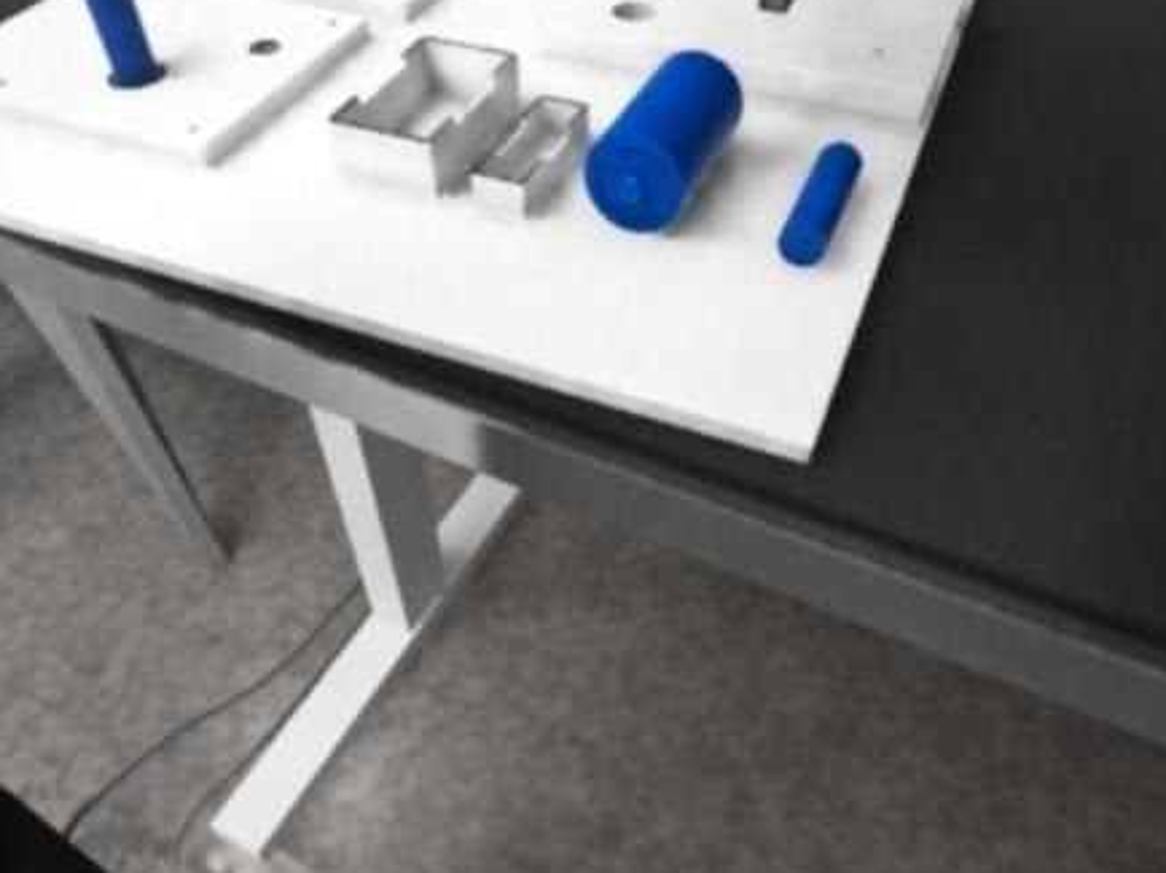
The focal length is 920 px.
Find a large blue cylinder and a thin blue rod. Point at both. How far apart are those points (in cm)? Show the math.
Large blue cylinder: pixel (675, 132), depth: about 27.4 cm
Thin blue rod: pixel (807, 218), depth: about 27.2 cm
Gap across the image: about 4.6 cm
Depth gap = 27.4 - 27.2 = 0.2 cm
Distance = sqrt(gap across the image^2 + depth gap^2) = sqrt(4.6^2 + 0.2^2) = 4.6 cm
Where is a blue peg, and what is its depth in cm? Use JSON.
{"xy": [122, 55], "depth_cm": 33.6}
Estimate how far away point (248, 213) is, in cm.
30.5
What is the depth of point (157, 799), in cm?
98.0
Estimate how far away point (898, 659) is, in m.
1.068
